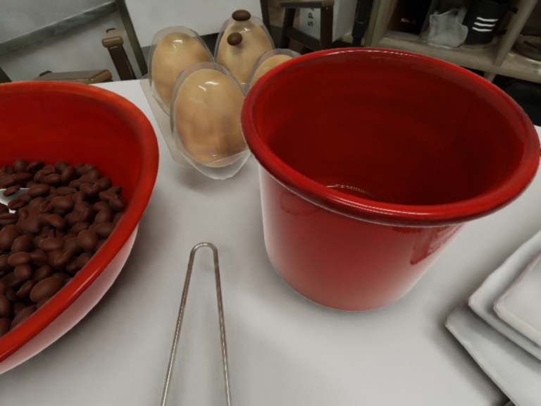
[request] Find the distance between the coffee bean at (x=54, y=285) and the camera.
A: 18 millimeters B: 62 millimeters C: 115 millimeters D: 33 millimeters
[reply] C
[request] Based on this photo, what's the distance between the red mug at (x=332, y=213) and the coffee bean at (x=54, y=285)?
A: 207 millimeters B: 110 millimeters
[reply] B
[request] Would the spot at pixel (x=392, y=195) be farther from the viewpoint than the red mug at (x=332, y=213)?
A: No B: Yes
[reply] B
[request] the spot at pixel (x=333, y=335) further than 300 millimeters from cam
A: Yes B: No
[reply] B
